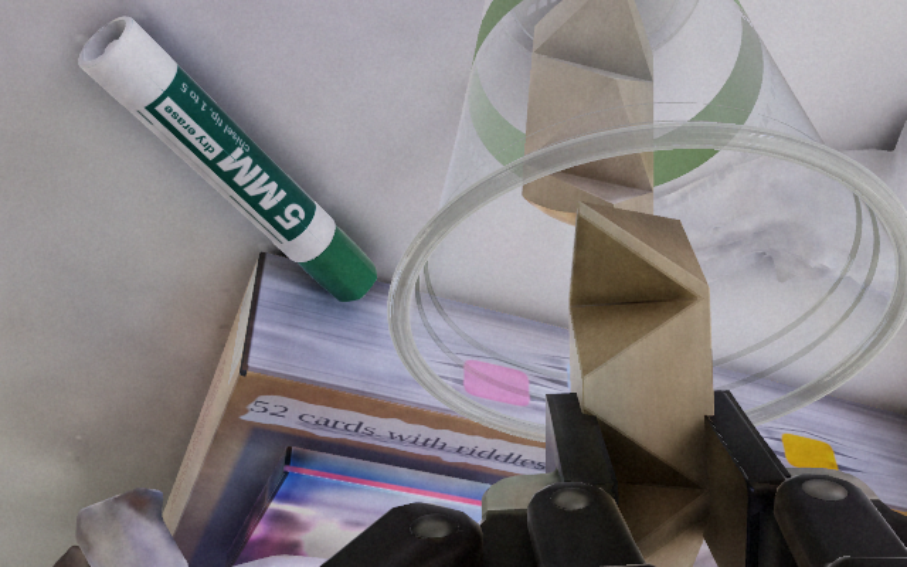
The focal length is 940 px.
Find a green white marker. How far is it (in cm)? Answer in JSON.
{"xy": [111, 65], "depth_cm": 24.1}
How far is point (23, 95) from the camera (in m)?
0.272
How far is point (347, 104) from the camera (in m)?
0.273
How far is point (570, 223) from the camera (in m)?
0.212
